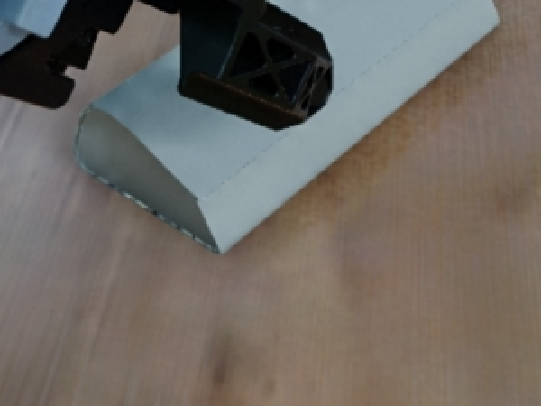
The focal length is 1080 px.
What is the depth value of the point at x=247, y=125?

Around 0.349 metres

Can you tell how far the point at x=253, y=8 is from the camera?

Around 0.242 metres

Depth estimate for the point at x=330, y=71, please.

Around 0.302 metres

